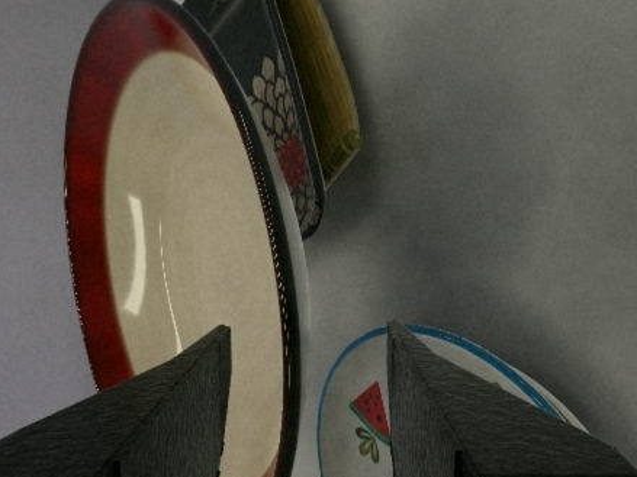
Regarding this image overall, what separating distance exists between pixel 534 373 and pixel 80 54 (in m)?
0.246

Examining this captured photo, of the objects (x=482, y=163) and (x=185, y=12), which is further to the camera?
(x=482, y=163)

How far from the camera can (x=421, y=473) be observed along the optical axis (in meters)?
0.109

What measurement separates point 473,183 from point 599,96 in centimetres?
7.7

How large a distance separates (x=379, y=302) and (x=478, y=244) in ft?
0.286

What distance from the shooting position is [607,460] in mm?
81

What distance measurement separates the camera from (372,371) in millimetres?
366

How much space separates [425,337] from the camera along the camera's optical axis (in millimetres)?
318

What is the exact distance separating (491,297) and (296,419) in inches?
7.24

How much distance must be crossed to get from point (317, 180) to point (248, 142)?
0.183 m

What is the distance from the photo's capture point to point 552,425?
3.62 inches

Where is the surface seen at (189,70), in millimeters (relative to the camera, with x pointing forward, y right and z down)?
(230, -45, -58)

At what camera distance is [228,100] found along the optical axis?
0.171 meters

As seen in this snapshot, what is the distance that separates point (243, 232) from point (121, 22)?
0.285ft

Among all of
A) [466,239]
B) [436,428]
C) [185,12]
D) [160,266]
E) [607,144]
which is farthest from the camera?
[466,239]

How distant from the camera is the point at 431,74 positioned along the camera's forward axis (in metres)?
0.344

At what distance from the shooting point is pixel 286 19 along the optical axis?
416mm

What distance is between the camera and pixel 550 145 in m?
0.291

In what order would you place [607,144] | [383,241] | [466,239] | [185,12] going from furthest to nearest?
[383,241]
[466,239]
[607,144]
[185,12]

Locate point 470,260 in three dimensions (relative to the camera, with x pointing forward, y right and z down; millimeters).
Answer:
(335, 78, 11)

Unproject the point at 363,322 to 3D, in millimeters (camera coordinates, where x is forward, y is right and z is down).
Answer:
(410, 28, 53)

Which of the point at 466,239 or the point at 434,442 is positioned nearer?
the point at 434,442

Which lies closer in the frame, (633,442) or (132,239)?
(633,442)
